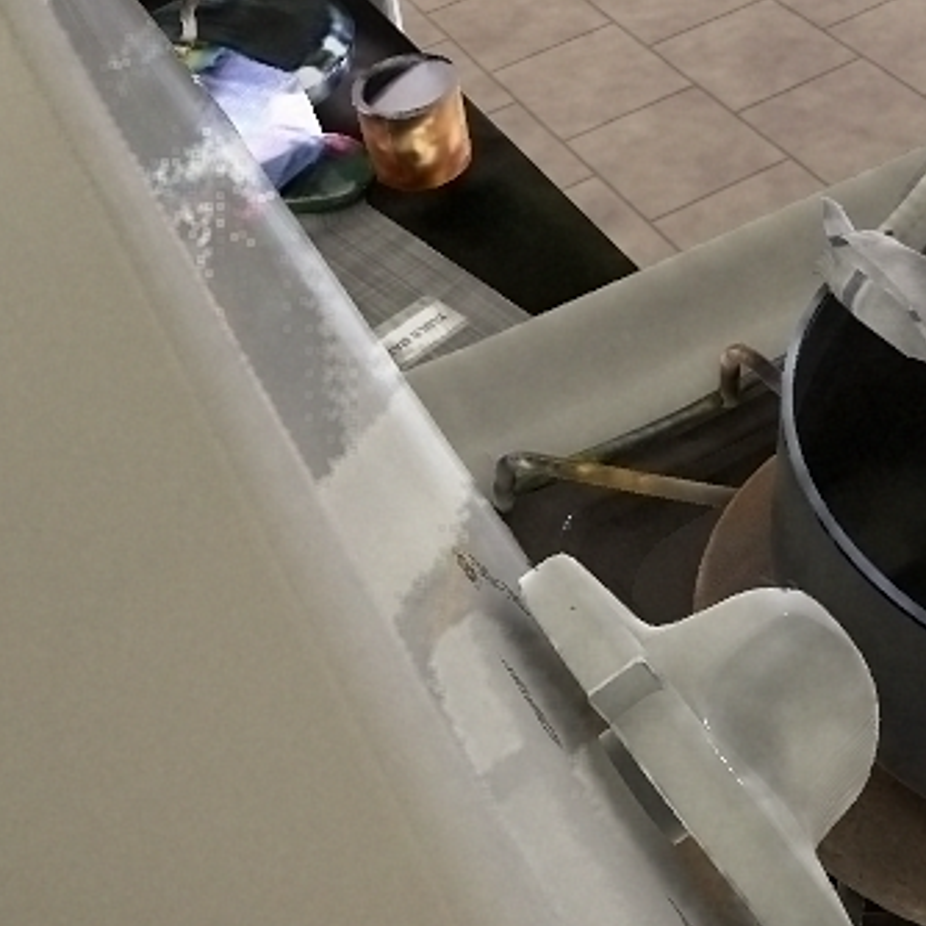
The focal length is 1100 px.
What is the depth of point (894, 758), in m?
0.266
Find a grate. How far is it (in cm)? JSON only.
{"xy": [766, 370], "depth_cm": 39.9}
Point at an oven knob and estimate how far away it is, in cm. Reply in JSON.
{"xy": [772, 705], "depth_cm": 10.7}
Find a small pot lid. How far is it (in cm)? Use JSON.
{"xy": [292, 37], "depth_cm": 92.1}
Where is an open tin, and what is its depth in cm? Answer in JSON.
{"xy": [422, 95], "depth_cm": 84.5}
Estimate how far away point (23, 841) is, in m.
0.061
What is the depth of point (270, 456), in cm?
6.7
